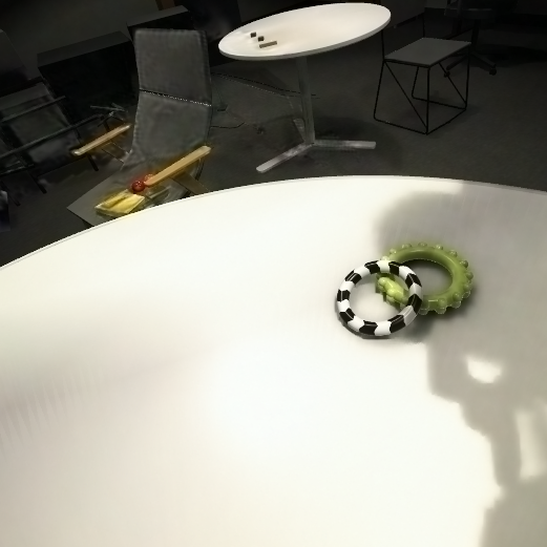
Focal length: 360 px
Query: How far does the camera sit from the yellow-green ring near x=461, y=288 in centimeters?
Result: 25.0 centimeters
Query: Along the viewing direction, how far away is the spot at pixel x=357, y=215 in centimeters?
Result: 34.5 centimeters
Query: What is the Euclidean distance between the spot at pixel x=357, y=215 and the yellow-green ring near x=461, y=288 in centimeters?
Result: 12.6 centimeters
